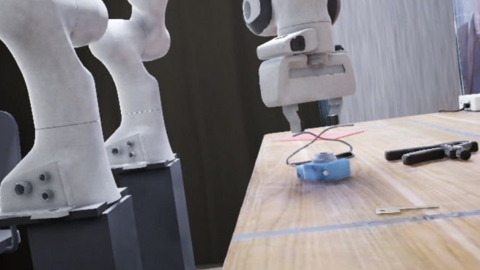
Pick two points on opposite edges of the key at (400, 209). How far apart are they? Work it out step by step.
True size ~ 6.9 cm
Endpoints: (376, 211), (439, 207)
Size in pixels = sqrt((439 - 376)**2 + (211 - 207)**2) = 63 px
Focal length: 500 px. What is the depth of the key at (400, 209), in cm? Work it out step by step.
Depth = focal length * true size / size in pixels = 500 * 6.9 / 63 = 54.8 cm
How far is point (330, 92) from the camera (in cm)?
82.7
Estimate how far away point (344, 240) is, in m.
0.50
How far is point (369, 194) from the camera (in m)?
0.68
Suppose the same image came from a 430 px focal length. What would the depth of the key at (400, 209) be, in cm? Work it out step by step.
Depth = focal length * true size / size in pixels = 430 * 6.9 / 63 = 47.1 cm
